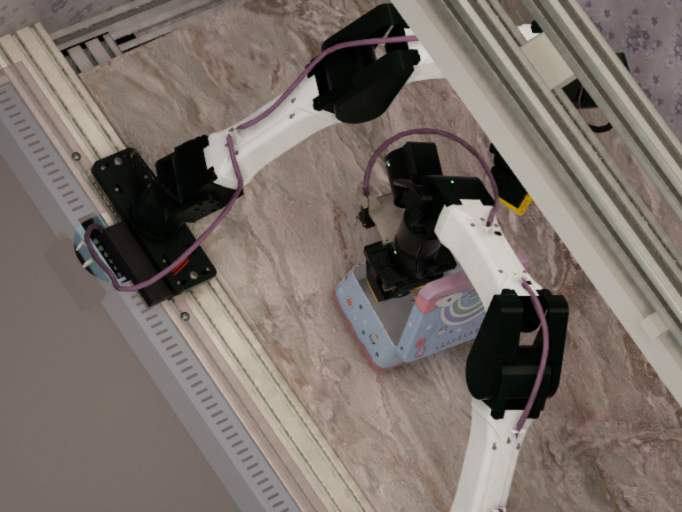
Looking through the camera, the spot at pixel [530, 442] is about 3.96 meters away.
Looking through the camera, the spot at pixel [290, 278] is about 3.93 meters away.
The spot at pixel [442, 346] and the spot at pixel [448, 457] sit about 0.14 meters from each other.
